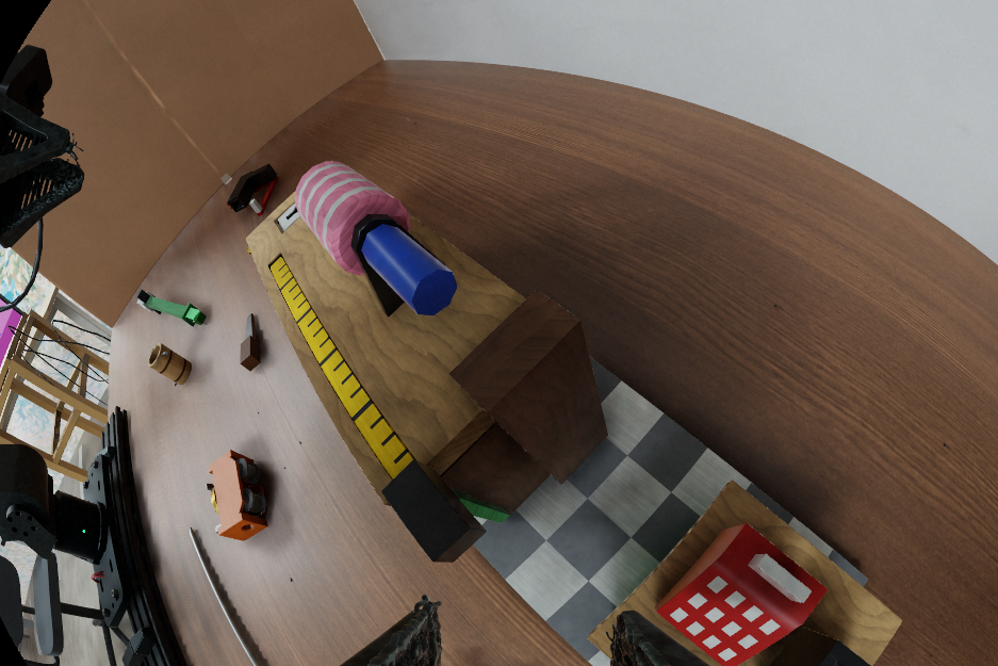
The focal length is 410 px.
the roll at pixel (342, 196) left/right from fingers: 6cm left
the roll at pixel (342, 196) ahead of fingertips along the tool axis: 7cm
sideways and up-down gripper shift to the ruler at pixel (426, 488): 3cm left, then 2cm up
